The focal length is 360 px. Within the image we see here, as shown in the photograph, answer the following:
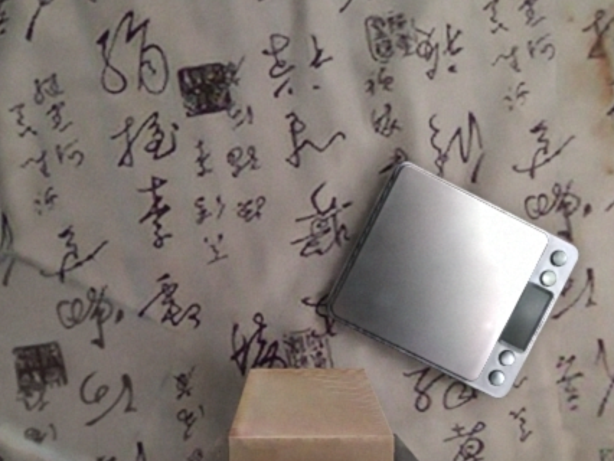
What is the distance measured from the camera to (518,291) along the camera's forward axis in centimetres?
22.0

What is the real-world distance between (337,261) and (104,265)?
15.0 centimetres

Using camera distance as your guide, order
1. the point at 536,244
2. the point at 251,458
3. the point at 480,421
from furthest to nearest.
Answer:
the point at 480,421 > the point at 536,244 > the point at 251,458

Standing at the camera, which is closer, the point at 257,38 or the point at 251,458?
the point at 251,458

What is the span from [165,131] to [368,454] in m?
0.207

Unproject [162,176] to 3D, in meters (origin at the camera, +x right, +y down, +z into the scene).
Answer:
(-0.092, -0.034, 0.229)

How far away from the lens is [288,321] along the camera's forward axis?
0.761 feet

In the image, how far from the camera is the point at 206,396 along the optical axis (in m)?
0.236

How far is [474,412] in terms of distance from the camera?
24.1 centimetres

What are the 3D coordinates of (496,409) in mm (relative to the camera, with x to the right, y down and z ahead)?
(123, 117, 239)

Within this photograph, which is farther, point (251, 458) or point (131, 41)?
point (131, 41)

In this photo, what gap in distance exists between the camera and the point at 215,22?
226 mm

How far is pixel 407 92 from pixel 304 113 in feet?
0.211

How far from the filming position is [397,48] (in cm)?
22.5

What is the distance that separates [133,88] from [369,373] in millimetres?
238

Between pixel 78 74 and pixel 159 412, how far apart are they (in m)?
0.223

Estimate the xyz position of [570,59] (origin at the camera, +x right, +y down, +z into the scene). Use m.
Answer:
(0.167, -0.108, 0.234)

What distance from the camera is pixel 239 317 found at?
9.10 inches

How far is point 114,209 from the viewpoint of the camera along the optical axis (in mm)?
231

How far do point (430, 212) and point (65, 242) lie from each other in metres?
0.229

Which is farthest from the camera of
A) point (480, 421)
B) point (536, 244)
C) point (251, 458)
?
point (480, 421)

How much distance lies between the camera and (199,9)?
0.226 m

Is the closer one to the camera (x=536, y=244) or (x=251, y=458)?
(x=251, y=458)
